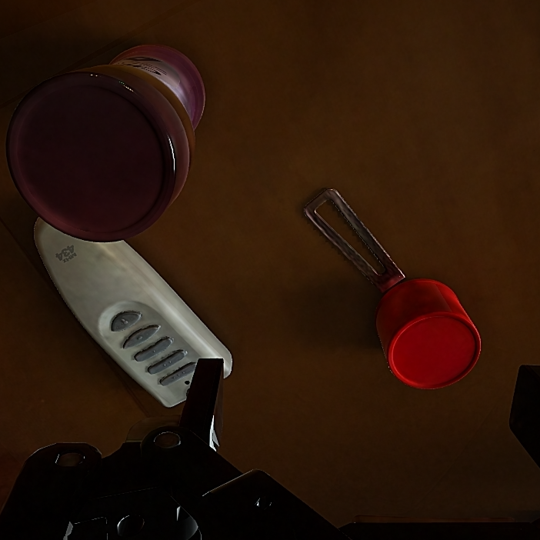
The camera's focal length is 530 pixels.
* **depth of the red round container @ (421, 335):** 273 mm
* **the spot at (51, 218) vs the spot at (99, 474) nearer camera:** the spot at (99, 474)
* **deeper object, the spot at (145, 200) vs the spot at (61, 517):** the spot at (145, 200)
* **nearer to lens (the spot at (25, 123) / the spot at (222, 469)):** the spot at (222, 469)
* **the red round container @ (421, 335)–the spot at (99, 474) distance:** 204 mm
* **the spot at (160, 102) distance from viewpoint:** 152 mm
